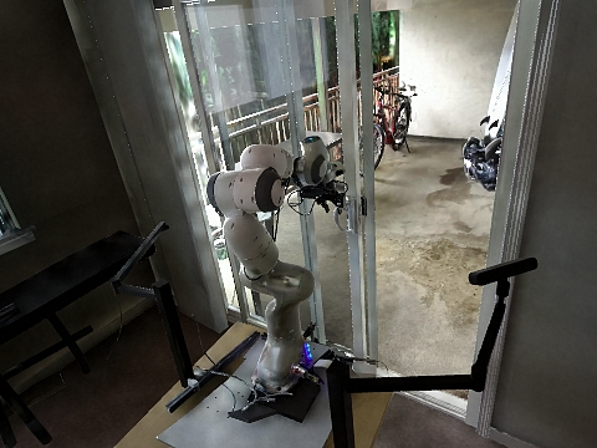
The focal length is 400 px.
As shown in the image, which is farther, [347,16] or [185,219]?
[185,219]

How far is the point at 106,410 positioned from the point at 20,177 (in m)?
1.372

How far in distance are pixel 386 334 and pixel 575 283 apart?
4.860ft

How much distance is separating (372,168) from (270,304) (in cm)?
78.7

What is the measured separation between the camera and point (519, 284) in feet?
4.737

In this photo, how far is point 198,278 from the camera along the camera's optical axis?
99.49 inches

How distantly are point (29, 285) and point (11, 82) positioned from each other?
106.7 centimetres

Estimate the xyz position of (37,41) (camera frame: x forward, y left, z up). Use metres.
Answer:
(2.177, 1.397, 0.979)

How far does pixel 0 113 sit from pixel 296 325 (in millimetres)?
1951

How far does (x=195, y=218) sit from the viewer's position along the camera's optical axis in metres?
2.317

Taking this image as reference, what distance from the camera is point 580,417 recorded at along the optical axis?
1.537 meters

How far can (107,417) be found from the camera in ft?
7.265

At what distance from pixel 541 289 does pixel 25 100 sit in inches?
103.31

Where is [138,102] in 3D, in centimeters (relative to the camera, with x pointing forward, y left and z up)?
(211.8, 83.9, 63.9)

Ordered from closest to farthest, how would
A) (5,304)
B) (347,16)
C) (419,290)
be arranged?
(347,16) → (5,304) → (419,290)

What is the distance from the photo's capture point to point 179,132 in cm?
211.8

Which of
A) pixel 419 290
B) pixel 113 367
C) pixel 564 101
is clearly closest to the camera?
pixel 564 101

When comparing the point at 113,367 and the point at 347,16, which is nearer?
the point at 347,16

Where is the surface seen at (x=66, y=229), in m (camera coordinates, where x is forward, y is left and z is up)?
(2.473, 1.415, -0.034)

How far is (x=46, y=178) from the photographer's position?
2332 mm

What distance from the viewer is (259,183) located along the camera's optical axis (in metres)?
0.981

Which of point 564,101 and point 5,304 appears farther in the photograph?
point 5,304

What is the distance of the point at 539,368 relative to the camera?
5.077 ft
